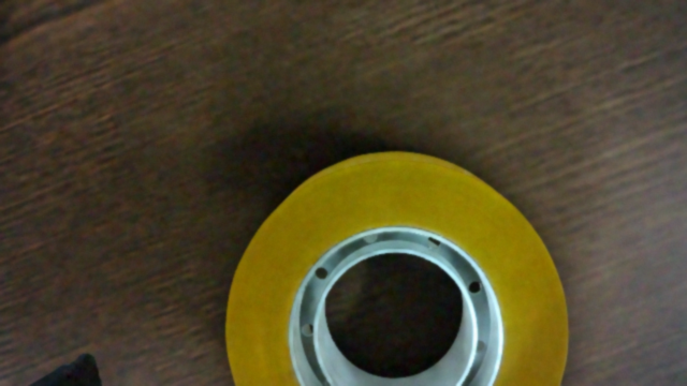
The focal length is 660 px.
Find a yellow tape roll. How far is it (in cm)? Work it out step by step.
Position in the image: (377, 189)
Edge pixels: (237, 268), (555, 268)
Size in the image = 555 − 237 = 318 px
Physical size ≈ 4.9 cm
Distance from the camera = focal length × physical size / size in the image = 660 × 4.9 / 318 = 10.2 cm
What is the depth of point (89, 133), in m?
0.122
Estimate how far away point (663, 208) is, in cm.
11.8
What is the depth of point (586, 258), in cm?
12.0
